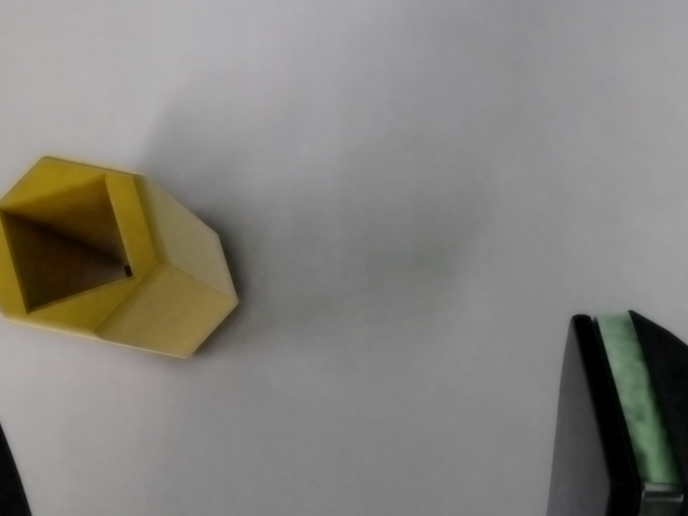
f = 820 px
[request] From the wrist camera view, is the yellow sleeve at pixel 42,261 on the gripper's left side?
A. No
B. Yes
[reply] B
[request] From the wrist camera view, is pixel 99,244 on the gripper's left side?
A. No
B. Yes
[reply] B
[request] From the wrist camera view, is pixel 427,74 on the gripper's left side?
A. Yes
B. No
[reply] B
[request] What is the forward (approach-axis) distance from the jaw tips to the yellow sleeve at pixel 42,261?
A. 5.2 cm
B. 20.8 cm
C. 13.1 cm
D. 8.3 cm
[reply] A
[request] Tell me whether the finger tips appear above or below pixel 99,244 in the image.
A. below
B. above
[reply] A
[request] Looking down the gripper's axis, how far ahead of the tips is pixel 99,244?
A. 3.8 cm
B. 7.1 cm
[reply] B
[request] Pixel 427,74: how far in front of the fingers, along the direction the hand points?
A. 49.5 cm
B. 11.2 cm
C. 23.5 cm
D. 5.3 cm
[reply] B
